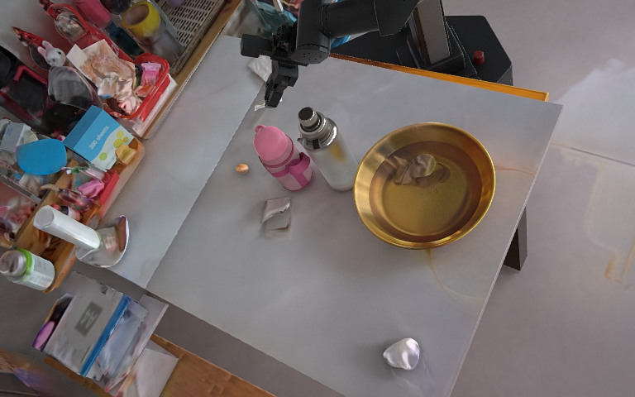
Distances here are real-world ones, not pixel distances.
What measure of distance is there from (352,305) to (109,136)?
2.787 feet

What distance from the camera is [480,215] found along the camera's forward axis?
1.152 meters

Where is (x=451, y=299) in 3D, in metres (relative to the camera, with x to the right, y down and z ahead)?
(0.283, 0.215, 1.180)

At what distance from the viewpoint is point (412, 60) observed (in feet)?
6.663

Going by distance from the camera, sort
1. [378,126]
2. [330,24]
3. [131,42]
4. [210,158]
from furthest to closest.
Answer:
[131,42]
[210,158]
[378,126]
[330,24]

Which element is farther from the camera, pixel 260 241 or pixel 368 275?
pixel 260 241

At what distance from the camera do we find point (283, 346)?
49.61 inches

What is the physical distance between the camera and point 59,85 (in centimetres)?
148.6

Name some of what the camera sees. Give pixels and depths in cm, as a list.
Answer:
- white cylinder (61, 222): 137.8 cm
- pink water bottle (295, 165): 129.0 cm
- gold basin (415, 195): 125.6 cm
- silver thermos (330, 155): 123.6 cm

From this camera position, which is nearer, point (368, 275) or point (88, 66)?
point (368, 275)

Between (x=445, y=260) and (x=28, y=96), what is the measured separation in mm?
1160

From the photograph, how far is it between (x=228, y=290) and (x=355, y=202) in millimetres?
390

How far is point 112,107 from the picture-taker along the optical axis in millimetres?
1641

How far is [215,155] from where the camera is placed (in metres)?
1.565

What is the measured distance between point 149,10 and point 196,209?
1.974 feet

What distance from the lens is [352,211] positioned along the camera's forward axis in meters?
1.347

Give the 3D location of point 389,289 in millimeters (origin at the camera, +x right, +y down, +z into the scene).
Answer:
(159, 201, 1235)

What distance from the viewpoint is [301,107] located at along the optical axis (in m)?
1.538
